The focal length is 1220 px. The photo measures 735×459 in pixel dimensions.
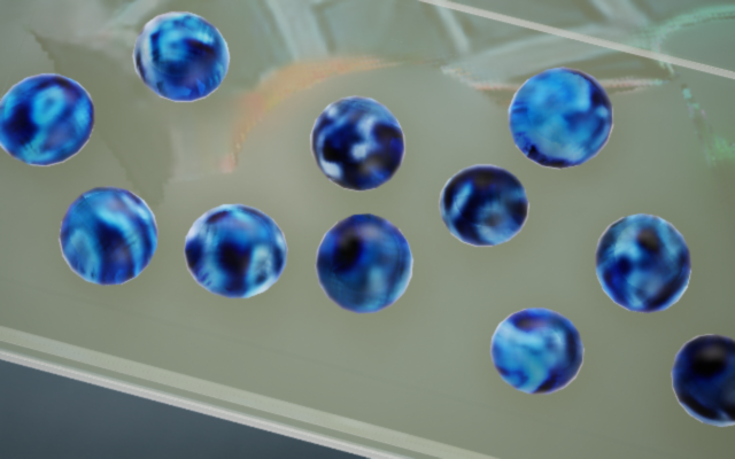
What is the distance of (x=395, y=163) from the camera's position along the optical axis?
35.3 centimetres

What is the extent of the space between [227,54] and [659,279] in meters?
0.142

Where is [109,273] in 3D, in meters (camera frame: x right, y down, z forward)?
(-0.071, 0.012, 0.339)

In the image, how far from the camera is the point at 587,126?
1.162 feet

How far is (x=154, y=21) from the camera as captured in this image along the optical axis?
36.2cm

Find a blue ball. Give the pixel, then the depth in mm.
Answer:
(349, 141), 349 mm

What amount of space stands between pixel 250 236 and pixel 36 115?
0.071 m

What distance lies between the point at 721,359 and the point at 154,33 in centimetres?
18.6

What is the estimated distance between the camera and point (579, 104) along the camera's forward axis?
1.163 feet

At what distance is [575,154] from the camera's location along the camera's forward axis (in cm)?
35.5

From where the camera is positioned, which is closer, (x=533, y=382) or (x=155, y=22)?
(x=533, y=382)

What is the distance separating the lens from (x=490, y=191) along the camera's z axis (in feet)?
1.131

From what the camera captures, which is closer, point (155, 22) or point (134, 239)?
point (134, 239)

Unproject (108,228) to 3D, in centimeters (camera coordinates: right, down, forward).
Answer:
(-7.1, 0.0, 33.8)

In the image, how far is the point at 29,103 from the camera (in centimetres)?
34.9

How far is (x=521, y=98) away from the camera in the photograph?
359 millimetres

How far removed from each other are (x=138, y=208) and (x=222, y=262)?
2.9 cm
